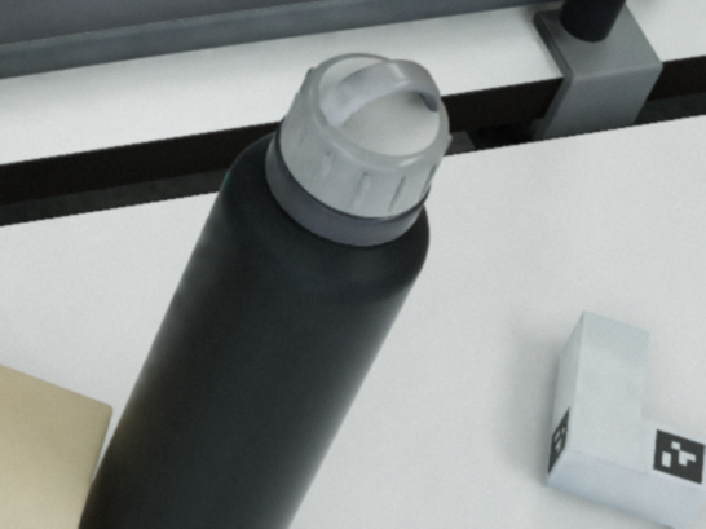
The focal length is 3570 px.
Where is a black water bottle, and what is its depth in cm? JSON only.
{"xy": [265, 322], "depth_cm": 118.3}
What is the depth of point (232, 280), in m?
1.184
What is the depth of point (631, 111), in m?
1.592
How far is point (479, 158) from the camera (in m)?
1.528
